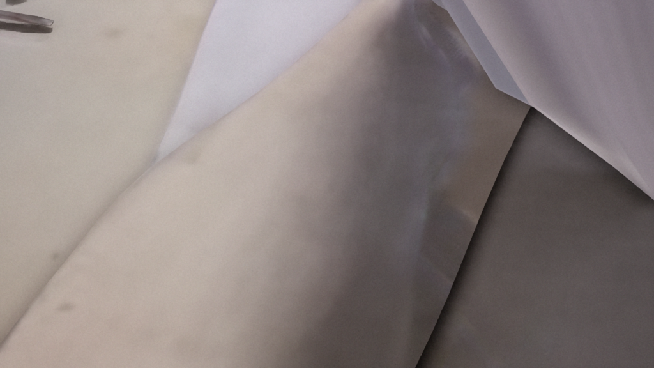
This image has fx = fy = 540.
Along the viewing direction, how far away is the spot at (221,238)? Round it. -> 14 cm
How much is the distance from the spot at (515,118) to the spot at (479,15)? Round it. -> 4 cm
How far back from the lens is the spot at (212,273)? Round it. -> 13 cm
What depth would a depth sensor at the camera report for the spot at (228,121)? Round it. -> 16 cm
Depth check: is the spot at (278,161) in front of the spot at (168,339) from the camera's point of view? Yes or no? -> no
How long would a straight line from the spot at (168,339) to the spot at (278,161) be? Round it. -> 5 cm
camera to the spot at (479,15) distance pls
Round it. -> 13 cm
What depth would a depth sensor at the camera report for the spot at (515,118)? Round it. -> 15 cm
